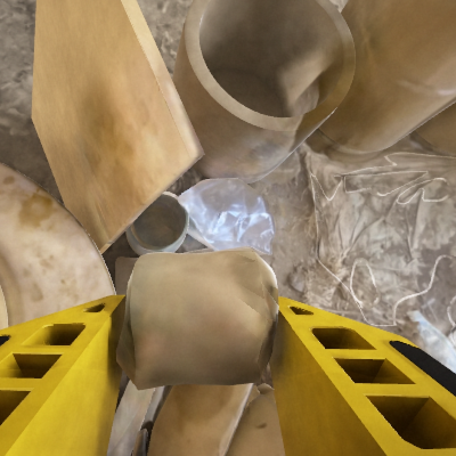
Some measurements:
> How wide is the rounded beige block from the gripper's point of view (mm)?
43 mm
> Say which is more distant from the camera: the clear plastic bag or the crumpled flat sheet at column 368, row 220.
the crumpled flat sheet
